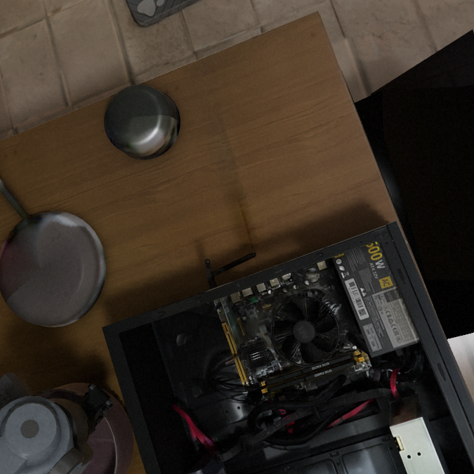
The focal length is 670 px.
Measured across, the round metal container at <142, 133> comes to 12.5 cm.
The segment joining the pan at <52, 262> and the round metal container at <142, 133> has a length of 26.1 cm.
